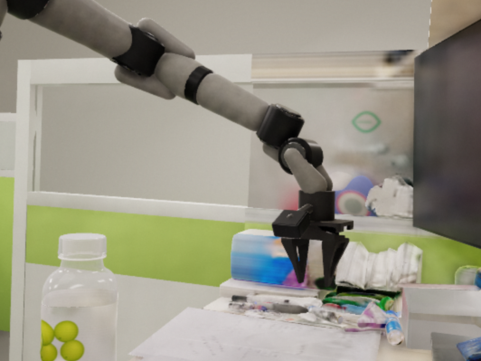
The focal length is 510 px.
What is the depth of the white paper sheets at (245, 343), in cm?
71.3
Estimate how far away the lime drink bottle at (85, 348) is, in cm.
40.9
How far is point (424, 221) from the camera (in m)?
0.907
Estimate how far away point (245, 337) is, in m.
0.732
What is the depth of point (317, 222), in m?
0.748
